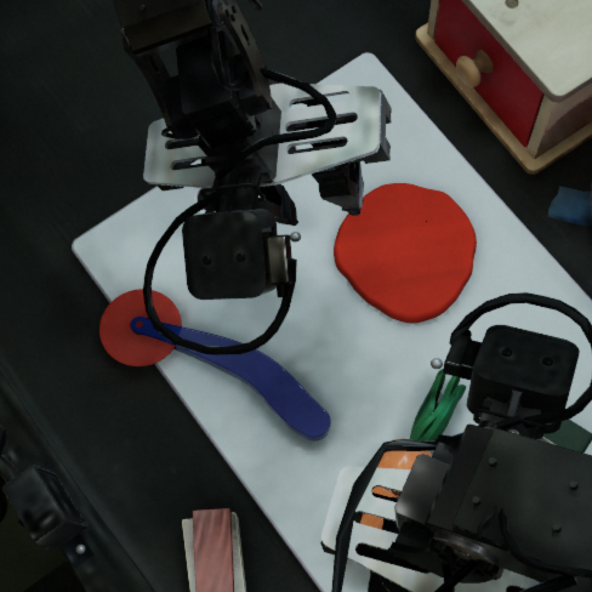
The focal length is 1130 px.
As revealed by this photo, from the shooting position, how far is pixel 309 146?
86.0cm

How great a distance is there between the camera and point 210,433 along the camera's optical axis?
2.565 ft

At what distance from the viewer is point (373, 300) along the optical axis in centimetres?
80.5

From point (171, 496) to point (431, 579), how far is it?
0.27 metres

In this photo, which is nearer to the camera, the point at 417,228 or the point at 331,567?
the point at 331,567

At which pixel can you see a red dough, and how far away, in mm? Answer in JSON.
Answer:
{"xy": [423, 263], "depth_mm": 812}

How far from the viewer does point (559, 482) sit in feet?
1.36

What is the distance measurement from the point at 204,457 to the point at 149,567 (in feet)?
0.27

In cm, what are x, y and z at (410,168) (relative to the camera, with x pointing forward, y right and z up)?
(85.1, 8.5, 9.5)

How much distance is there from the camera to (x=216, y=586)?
2.359 ft

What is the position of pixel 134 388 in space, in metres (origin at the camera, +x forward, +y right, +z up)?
(0.801, -0.115, -0.066)

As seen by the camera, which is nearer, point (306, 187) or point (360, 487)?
point (360, 487)

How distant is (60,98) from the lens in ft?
2.92

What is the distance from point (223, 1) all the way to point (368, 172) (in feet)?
0.99

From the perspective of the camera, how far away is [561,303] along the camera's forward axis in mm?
587

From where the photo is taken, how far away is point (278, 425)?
0.78m

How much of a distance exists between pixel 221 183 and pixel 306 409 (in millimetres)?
195

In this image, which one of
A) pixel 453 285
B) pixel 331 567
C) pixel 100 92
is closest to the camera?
pixel 331 567
